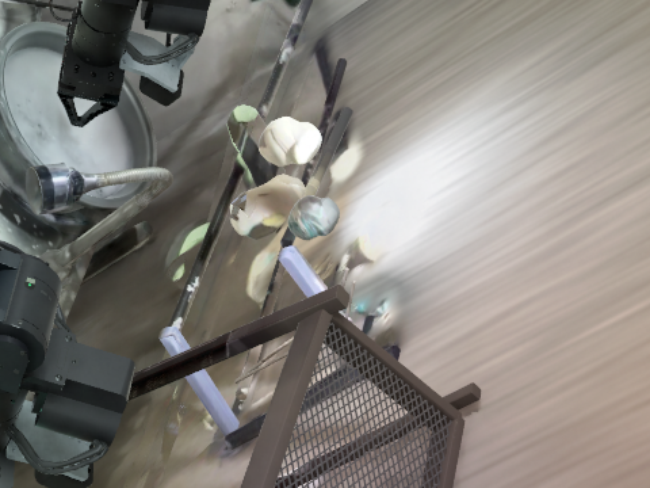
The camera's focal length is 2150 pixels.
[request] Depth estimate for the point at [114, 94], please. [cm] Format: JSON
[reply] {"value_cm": 230}
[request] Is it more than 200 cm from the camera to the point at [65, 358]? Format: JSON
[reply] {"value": false}
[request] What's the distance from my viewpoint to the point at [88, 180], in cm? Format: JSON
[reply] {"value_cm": 210}
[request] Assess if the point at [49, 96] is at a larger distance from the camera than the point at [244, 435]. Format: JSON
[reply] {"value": true}
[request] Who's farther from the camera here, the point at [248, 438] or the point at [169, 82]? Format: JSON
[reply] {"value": "point at [169, 82]"}
